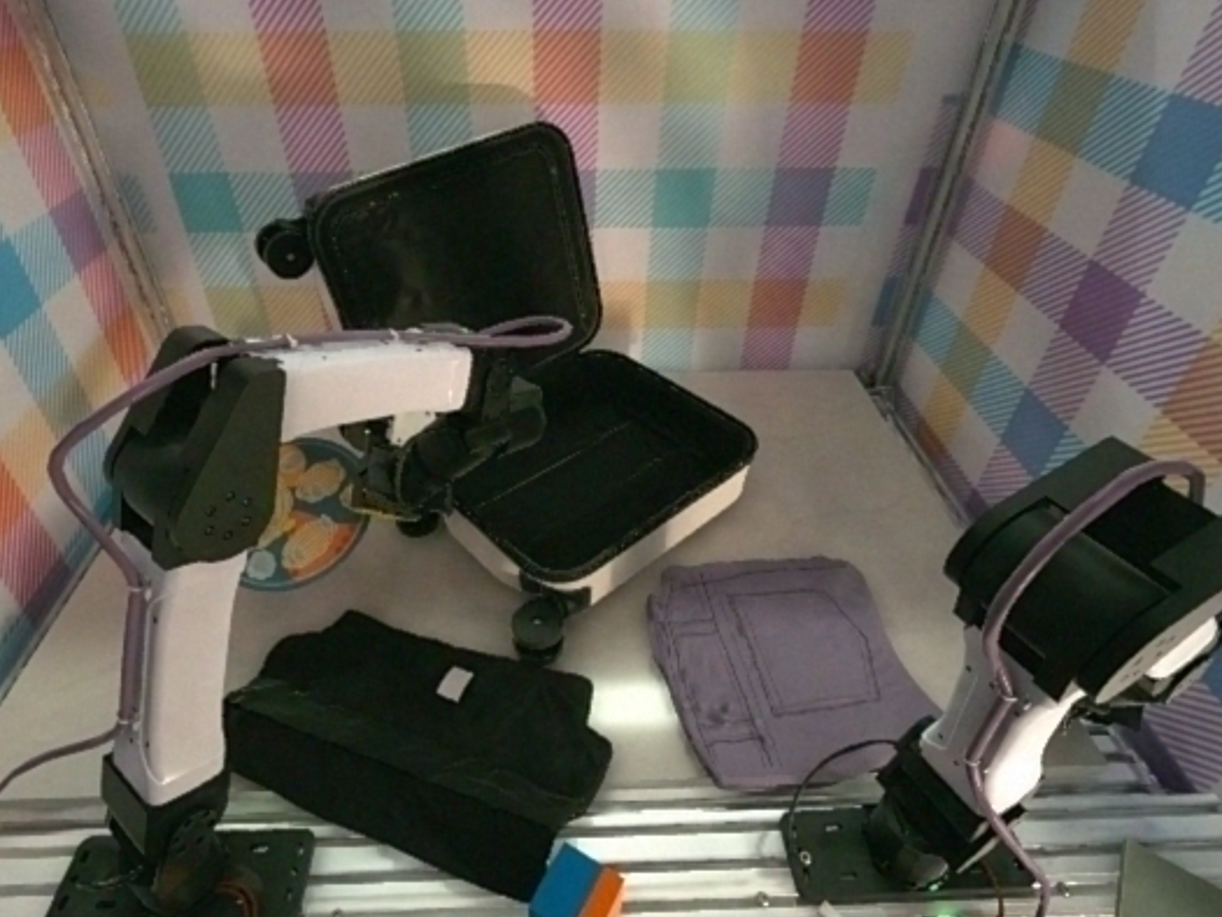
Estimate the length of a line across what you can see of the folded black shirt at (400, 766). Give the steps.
Actual span ≈ 19.6 cm
Opposite edges: (370, 837), (453, 645)
Span in pixels = √((453 - 370)² + (837 - 645)²) = 209 px
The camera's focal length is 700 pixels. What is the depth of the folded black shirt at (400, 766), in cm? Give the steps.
Distance from the camera = focal length × actual span / span in pixels = 700 × 19.6 / 209 = 65.6 cm
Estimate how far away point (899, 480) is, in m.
1.003
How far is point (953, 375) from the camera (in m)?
1.064
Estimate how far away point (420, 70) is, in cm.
92.9
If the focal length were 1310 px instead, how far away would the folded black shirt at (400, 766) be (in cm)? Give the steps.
Distance from the camera = focal length × actual span / span in pixels = 1310 × 19.6 / 209 = 122.9 cm
